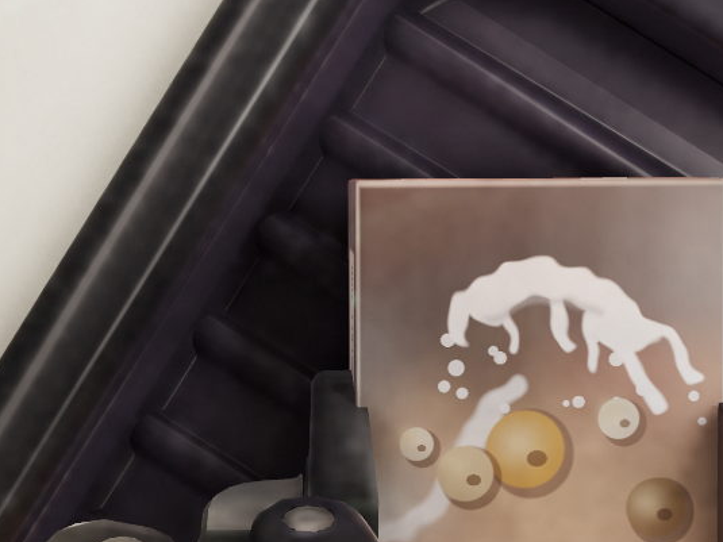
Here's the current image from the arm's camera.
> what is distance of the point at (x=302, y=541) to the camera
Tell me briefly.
0.121 m from the camera.
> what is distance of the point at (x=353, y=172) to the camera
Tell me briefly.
0.184 m from the camera.
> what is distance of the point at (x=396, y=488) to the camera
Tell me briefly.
0.157 m from the camera.
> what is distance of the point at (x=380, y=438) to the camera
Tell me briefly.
0.156 m from the camera.
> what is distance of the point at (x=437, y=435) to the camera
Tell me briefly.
0.157 m from the camera.
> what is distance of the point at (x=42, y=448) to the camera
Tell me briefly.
0.159 m from the camera.
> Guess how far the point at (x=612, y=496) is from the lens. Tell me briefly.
About 0.159 m from the camera.
